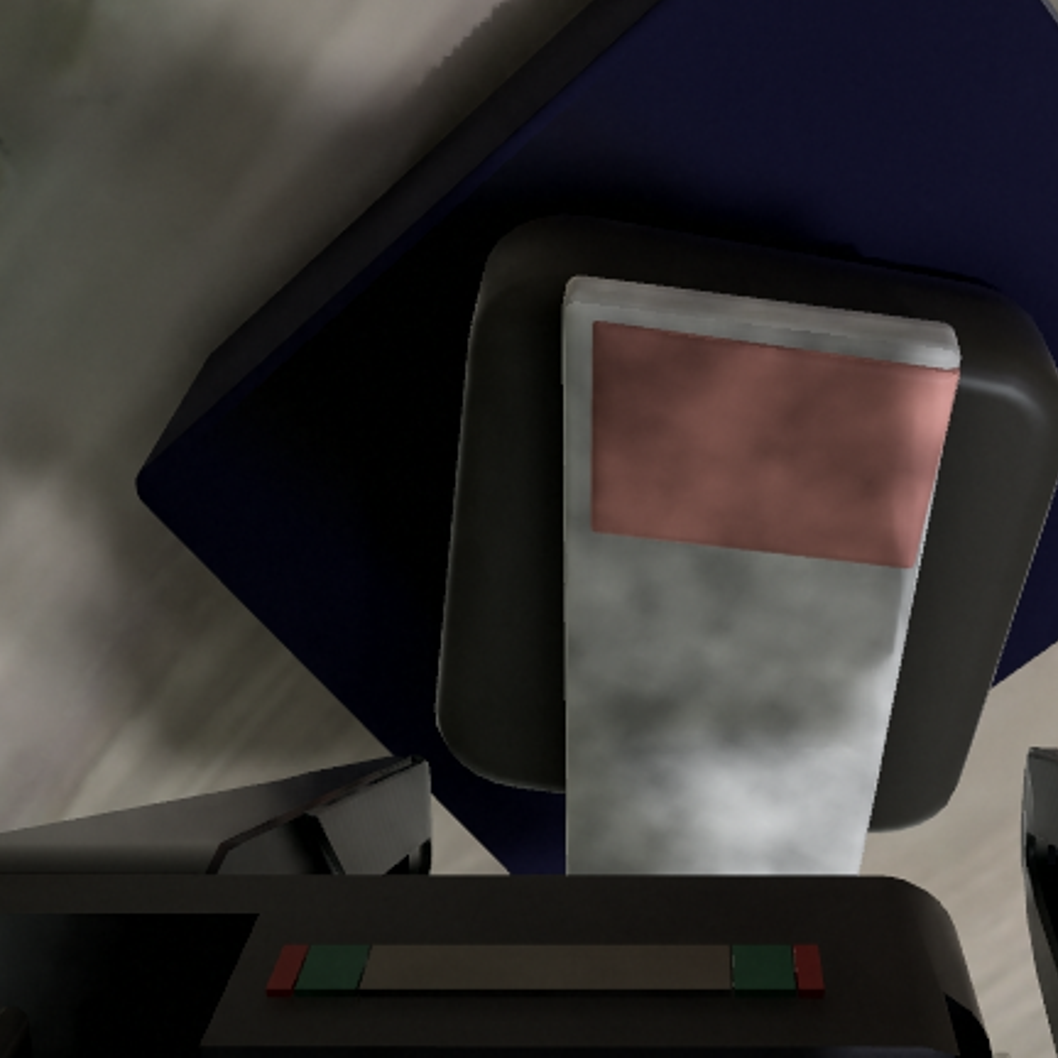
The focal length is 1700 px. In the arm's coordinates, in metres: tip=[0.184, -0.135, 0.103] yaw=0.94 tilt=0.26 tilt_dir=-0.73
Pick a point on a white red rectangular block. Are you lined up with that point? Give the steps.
White red rectangular block: at (701, 537)
Going straight down, the gripper lands at: (731, 601)
Error right in the image: about -0.005 m
Error up in the image: about 0.011 m
Image right, in the arm's axes = (cos(yaw), sin(yaw)) = (cos(0.94), sin(0.94)) = (0.590, 0.808)
Image up, in the arm's axes = (-sin(yaw), cos(yaw)) = (-0.808, 0.590)
Move = error right * image right + error up * image up = -0.005 * (0.590, 0.808) + 0.011 * (-0.808, 0.590) = (-0.012, 0.002) m
Goal = tip + move = (0.184, -0.135) + (-0.012, 0.002) = (0.172, -0.133) m
Length of the move = sqrt((-0.012)^2 + 0.002^2) = 0.012 m
Lined up (within 0.02 m)? 0.012 < 0.02, so yes
